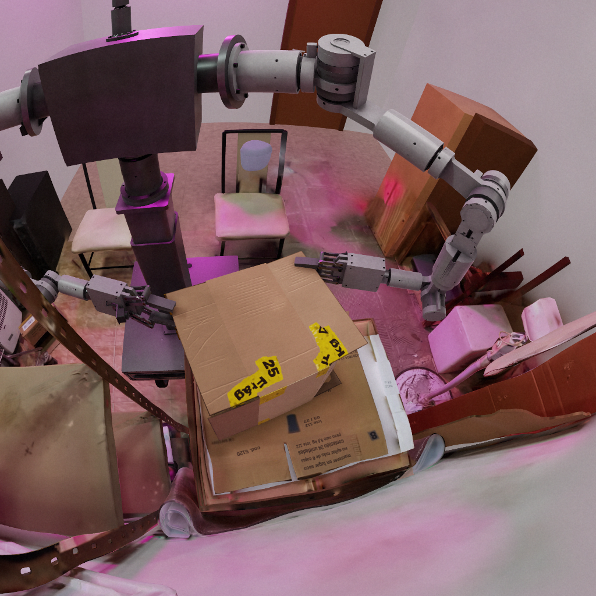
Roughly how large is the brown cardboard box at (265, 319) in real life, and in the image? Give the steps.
Real span ≈ 35.8 cm
Opposite edges: (247, 268), (297, 407)
Span in pixels = sqrt((297 - 247)^2 + (407 - 268)^2) = 148 px
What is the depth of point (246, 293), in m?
0.674
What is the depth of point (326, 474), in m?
0.681
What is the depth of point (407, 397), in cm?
170.2
